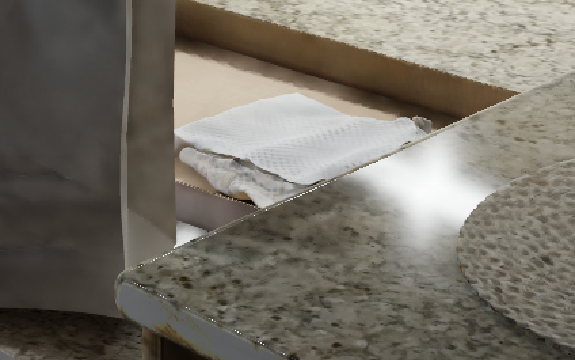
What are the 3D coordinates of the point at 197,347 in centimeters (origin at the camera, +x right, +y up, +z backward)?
(-6.6, -12.2, -236.4)

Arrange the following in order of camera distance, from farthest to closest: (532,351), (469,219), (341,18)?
(341,18), (469,219), (532,351)

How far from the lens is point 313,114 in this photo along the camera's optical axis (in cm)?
290.1

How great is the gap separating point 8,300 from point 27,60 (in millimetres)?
206

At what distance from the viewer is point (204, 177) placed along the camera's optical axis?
9.192 ft

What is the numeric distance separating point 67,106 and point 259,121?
0.430 metres

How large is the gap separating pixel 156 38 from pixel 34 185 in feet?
0.510

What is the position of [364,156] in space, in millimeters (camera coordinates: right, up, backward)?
(66, 20, -2767)

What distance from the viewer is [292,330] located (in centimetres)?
233.1

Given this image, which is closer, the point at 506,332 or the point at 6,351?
the point at 506,332

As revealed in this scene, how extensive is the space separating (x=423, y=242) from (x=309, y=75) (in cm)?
57.4

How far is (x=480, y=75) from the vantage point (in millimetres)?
3026

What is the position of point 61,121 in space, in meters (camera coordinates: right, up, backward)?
(-0.173, 0.045, -2.480)

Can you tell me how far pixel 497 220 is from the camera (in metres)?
2.485

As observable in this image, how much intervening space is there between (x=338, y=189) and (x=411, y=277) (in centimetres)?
15.6

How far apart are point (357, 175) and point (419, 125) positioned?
257 mm

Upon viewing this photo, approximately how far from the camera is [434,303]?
237.2 cm

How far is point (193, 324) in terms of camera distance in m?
2.359

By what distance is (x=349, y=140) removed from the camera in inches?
110.94

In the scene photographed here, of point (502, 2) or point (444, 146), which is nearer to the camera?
point (444, 146)

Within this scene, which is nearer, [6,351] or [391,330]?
[391,330]

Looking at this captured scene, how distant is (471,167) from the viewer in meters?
2.579

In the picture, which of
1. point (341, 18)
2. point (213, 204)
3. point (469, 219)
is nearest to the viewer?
point (469, 219)
